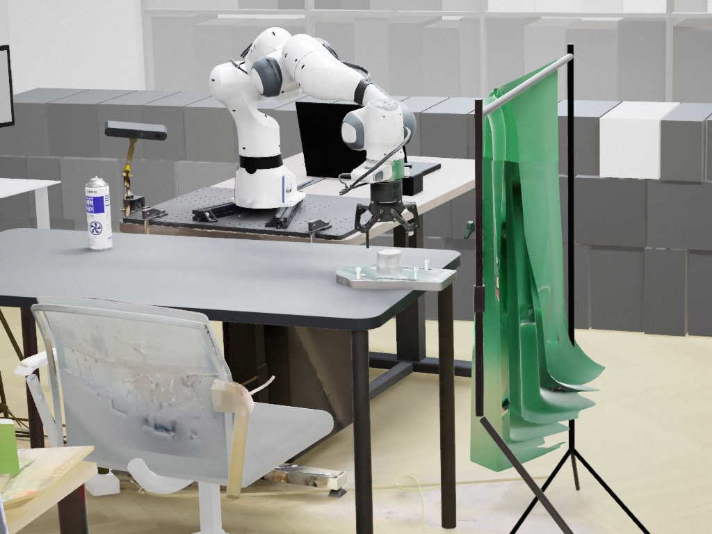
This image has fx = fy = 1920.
**Question:** Which sits further from the lens, the point at (357, 152) or the board seen at (348, 278)?
**Answer:** the point at (357, 152)

**Question:** What distance separates the spray can seen at (97, 192) from the camera in m?
**Answer:** 4.88 m

**Question:** Now find how far the board seen at (348, 278) is from the spray can seen at (97, 192). Use m.
**Answer:** 0.79 m

**Question:** Quick one: the point at (235, 90) or the point at (400, 233), which is farther out from the camera?
**Answer:** the point at (400, 233)

**Question:** the camera and the point at (411, 285) less than 7 m apart?
**Answer:** yep

**Question:** So how far away from us is the point at (94, 247) in this picture in m?
**Answer:** 4.91 m

